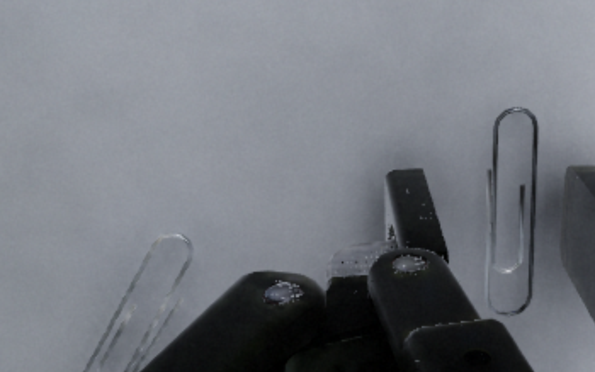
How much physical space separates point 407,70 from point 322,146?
23mm

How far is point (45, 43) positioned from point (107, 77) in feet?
0.043

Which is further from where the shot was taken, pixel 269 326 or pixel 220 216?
pixel 220 216

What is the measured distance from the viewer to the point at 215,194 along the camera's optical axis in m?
0.179

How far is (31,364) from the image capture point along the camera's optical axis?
196mm

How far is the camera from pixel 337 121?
0.172 metres

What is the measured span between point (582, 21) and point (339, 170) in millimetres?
57

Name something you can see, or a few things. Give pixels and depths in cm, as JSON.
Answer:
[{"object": "paper clip", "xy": [492, 199], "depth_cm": 17.6}]

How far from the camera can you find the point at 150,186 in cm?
17.9

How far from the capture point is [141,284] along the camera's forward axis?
188mm

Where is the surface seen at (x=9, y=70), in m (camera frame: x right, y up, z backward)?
(-0.056, 0.022, -0.170)

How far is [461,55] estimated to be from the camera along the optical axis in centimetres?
16.6

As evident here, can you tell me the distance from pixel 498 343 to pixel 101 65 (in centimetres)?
10.2

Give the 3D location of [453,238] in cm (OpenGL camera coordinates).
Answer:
(3.3, -1.1, -18.2)

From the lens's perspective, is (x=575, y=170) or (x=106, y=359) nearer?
(x=575, y=170)

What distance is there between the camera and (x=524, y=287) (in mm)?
187

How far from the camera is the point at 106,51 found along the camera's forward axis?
0.168m
